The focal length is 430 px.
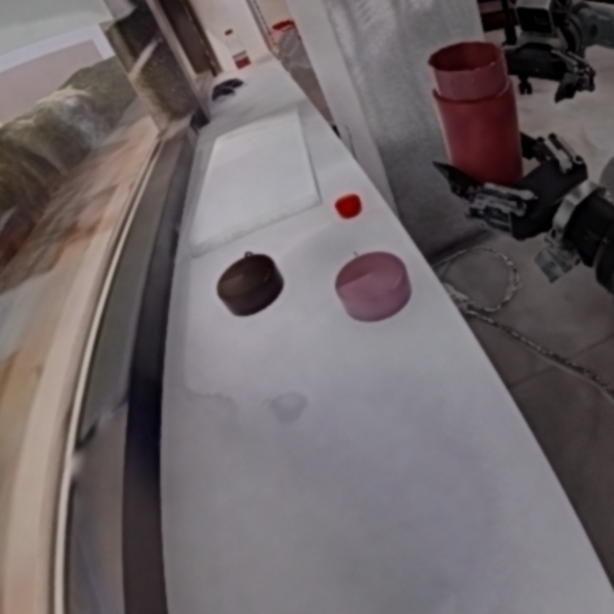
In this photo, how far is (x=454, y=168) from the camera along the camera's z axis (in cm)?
34.5

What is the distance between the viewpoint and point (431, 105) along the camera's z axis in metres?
0.714

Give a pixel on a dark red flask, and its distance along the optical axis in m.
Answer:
(479, 118), 0.283 m

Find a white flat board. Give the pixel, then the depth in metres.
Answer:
(276, 167), 0.638 metres

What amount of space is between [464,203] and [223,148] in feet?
2.079

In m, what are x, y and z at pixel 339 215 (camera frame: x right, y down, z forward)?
(0.038, -0.110, 0.502)

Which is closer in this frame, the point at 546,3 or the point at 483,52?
the point at 483,52

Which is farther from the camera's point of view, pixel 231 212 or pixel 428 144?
pixel 428 144

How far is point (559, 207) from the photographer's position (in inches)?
10.44

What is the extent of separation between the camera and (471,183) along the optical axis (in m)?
0.328

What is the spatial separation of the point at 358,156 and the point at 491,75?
688 mm

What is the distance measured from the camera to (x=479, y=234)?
3.064ft

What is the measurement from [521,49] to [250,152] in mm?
488

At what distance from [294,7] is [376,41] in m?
0.256

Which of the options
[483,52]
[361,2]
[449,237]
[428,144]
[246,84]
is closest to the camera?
[483,52]

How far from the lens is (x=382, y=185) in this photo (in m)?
0.842

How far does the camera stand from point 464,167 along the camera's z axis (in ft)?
1.093

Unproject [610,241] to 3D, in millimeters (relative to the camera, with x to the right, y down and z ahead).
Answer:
(201, -48, 231)

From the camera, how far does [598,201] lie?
251 millimetres
